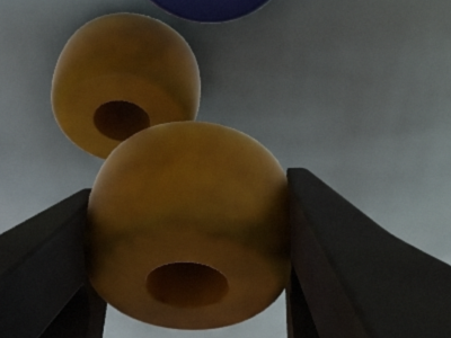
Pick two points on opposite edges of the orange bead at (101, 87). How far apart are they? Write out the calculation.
Physical span ≈ 2.8 cm
Opposite edges: (53, 109), (191, 49)
Span in pixels = sqrt((191 - 53)^2 + (109 - 49)^2) = 150 px
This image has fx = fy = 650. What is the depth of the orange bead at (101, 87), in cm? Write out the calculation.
Depth = focal length * physical span / span in pixels = 650 * 2.8 / 150 = 12.1 cm
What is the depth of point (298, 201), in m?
0.074
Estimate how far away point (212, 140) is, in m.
0.082
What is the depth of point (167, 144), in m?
0.081
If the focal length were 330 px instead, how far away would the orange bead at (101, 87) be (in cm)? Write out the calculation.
Depth = focal length * physical span / span in pixels = 330 * 2.8 / 150 = 6.2 cm
